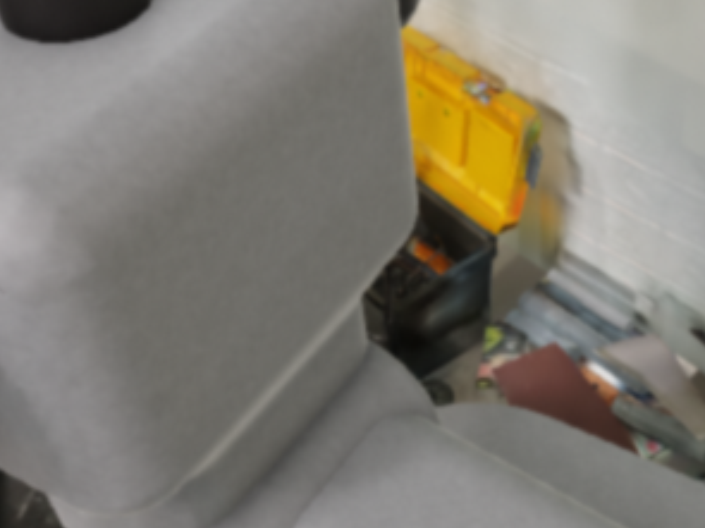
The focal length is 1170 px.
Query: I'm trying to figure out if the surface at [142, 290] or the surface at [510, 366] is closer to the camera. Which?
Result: the surface at [142, 290]
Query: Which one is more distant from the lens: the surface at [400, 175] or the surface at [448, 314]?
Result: the surface at [448, 314]
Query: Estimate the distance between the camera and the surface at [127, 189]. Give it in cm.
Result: 52.6 cm
